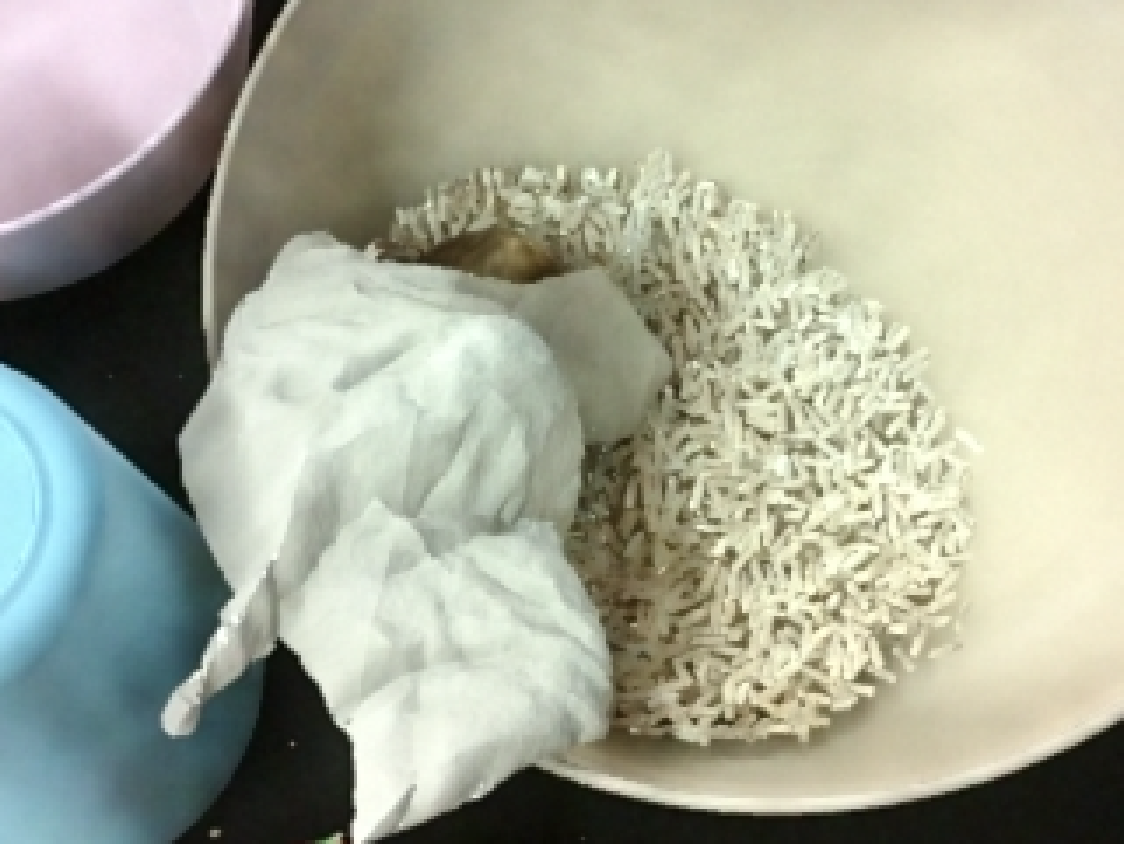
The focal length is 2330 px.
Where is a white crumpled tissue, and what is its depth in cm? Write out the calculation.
Location: (421, 429)
Endpoints: (356, 797), (449, 270)
Span in pixels = sqrt((449 - 356)^2 + (797 - 270)^2) = 535 px
Real span ≈ 8.9 cm
Depth = focal length * real span / span in pixels = 2330 * 8.9 / 535 = 38.8 cm
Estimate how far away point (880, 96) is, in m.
0.448
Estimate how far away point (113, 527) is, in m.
0.352
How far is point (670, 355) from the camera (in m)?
0.425
